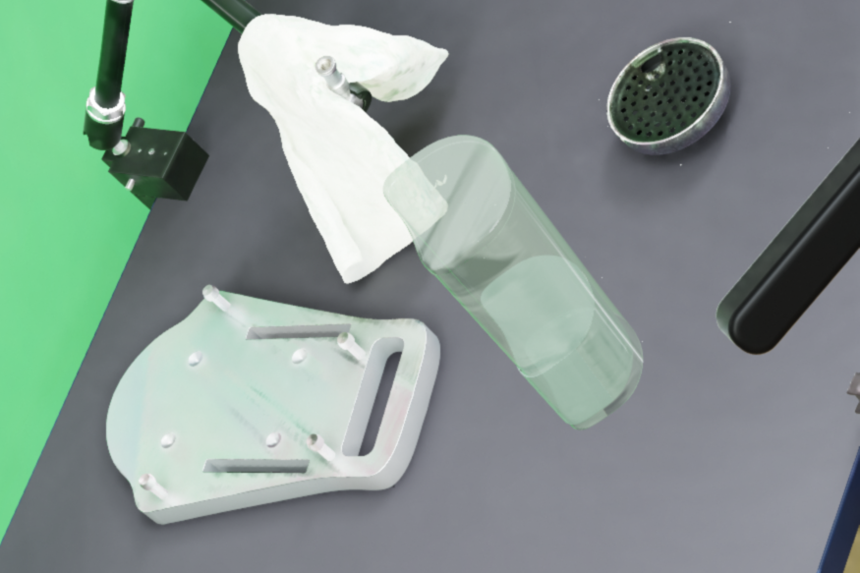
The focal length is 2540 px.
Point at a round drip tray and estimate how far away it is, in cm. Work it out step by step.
Pixel: (693, 133)
Edge pixels: (624, 141), (715, 50)
Size in pixels = √((715 − 624)² + (141 − 50)²) = 129 px
Physical size ≈ 9.1 cm
Depth = focal length × physical size ÷ size in pixels = 2540 × 9.1 ÷ 129 = 179.2 cm
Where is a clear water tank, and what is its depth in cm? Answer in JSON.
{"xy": [473, 256], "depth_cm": 157.6}
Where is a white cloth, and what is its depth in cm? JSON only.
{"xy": [332, 166], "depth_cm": 184.4}
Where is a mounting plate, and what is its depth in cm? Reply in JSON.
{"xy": [180, 453], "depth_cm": 189.6}
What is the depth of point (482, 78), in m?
1.946
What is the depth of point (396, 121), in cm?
197.4
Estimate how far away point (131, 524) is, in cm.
192.0
